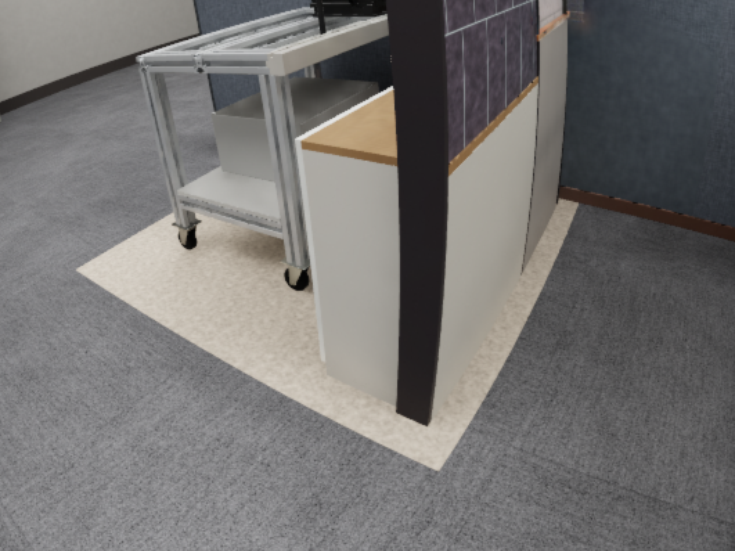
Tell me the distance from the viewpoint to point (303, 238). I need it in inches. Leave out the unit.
41.9
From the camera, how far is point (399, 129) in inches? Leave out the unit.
22.2
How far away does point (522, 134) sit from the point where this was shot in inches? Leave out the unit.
33.5
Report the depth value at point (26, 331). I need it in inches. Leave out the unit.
40.0
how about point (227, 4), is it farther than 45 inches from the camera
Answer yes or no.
yes
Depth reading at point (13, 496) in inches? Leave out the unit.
26.1
